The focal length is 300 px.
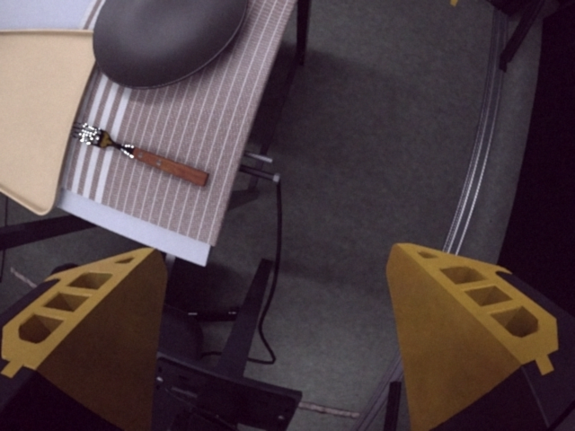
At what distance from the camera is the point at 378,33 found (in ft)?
3.14

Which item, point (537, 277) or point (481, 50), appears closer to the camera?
point (537, 277)

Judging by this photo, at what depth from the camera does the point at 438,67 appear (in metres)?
0.97

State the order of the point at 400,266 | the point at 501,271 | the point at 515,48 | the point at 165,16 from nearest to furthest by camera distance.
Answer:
the point at 501,271 < the point at 400,266 < the point at 165,16 < the point at 515,48

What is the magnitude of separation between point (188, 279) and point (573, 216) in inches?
54.59

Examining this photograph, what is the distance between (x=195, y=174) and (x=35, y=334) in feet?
0.91

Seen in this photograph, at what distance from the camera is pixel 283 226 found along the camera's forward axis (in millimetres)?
1043

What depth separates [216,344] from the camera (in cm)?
109.8

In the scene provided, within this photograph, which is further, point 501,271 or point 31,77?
point 31,77

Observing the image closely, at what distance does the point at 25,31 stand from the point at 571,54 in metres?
1.67

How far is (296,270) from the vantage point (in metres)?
1.06

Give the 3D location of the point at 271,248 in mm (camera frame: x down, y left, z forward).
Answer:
(116, 56, 1052)

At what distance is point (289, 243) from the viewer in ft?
3.44

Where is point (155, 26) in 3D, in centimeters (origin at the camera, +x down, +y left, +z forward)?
(-23.4, 16.3, 29.2)

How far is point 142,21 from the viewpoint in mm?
291

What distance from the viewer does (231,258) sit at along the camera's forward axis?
1.06m

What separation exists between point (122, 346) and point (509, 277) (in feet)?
0.34
